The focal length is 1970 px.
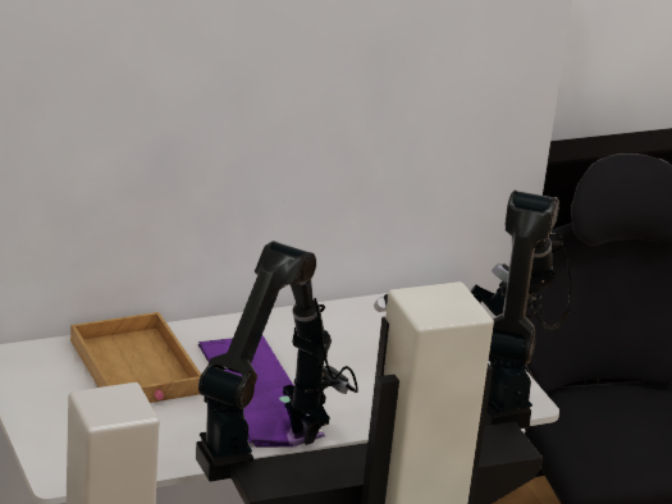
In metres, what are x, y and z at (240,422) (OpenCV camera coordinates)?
(-0.185, 0.330, 3.795)

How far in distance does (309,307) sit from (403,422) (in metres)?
0.48

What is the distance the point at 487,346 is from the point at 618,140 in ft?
5.39

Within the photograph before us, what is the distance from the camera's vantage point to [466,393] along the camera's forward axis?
3602 mm

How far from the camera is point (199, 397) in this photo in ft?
14.15

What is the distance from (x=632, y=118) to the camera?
201.57 inches

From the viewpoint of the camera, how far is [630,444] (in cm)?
482.6

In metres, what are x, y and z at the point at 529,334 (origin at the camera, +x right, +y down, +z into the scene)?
(0.393, 0.168, 3.999)

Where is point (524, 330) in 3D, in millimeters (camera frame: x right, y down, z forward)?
(383, 160, 4000)

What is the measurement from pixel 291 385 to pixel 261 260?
427mm

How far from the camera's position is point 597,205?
4.73 meters

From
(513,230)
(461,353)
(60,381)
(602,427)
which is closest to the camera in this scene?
(461,353)

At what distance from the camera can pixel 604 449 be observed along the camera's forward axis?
4797mm

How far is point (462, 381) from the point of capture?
3.59 meters

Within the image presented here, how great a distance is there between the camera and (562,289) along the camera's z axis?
4.92 metres

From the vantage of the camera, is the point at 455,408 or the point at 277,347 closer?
the point at 455,408

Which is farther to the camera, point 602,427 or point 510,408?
point 602,427

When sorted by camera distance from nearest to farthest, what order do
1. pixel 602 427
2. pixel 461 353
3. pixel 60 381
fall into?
pixel 461 353 → pixel 60 381 → pixel 602 427

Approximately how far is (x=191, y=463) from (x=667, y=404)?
4.795 feet

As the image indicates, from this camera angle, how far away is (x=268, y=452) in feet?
13.62

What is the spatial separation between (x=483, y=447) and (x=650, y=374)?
1.18 metres

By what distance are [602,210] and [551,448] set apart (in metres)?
0.59

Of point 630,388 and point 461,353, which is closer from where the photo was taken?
point 461,353
